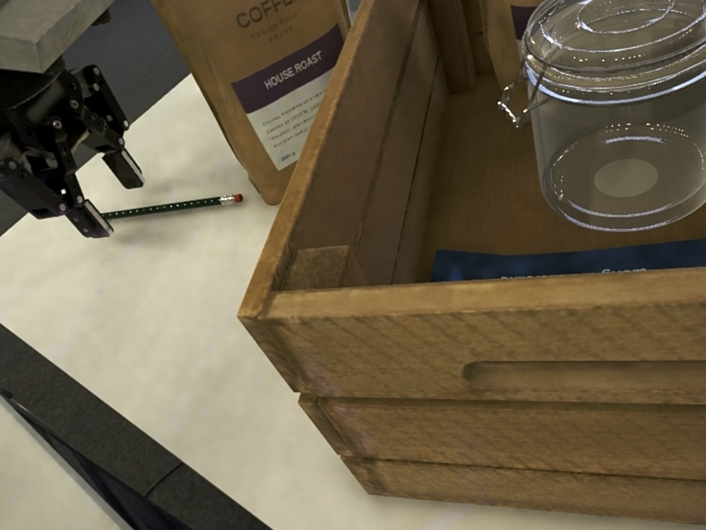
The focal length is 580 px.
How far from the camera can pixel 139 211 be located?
51.5cm

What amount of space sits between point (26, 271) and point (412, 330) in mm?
474

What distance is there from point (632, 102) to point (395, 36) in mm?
140

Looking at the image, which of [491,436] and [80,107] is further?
[80,107]

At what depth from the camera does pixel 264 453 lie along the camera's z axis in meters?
0.309

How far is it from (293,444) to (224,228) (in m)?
0.212

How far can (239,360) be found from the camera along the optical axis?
362mm

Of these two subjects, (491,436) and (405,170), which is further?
(405,170)

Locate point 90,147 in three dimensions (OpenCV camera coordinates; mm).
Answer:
(-227, -101, 505)

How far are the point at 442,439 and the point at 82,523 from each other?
20.4cm

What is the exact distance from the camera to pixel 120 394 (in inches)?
14.81

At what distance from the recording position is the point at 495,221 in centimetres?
36.0

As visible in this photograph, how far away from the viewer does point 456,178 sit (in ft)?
1.312

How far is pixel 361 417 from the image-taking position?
0.213 metres

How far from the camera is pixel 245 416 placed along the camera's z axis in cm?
33.0

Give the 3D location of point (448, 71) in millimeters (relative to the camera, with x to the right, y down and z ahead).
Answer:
(74, -150, 458)

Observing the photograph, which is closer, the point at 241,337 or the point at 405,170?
the point at 405,170
